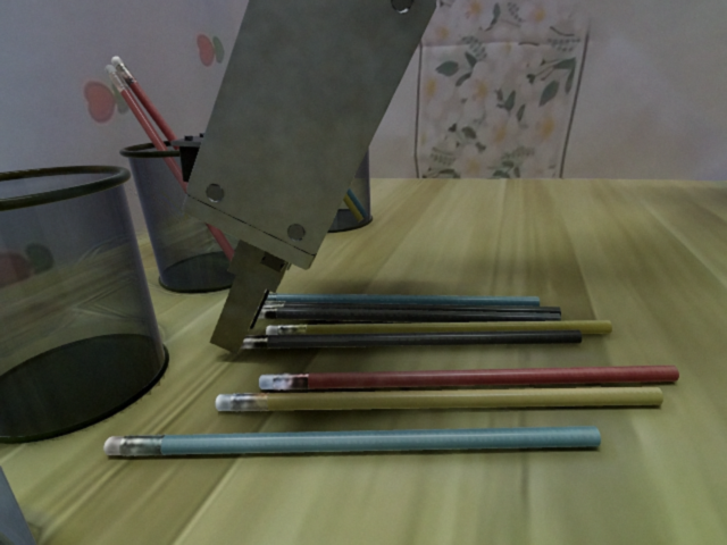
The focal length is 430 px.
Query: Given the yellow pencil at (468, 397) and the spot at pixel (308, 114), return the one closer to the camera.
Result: the spot at pixel (308, 114)
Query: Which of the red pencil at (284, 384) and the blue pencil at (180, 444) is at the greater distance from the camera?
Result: the red pencil
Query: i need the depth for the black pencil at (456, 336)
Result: about 0.224 meters
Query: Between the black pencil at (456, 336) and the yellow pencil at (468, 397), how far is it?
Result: about 0.049 meters
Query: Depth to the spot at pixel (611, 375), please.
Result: about 0.189 meters
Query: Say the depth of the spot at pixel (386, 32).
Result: about 0.111 meters
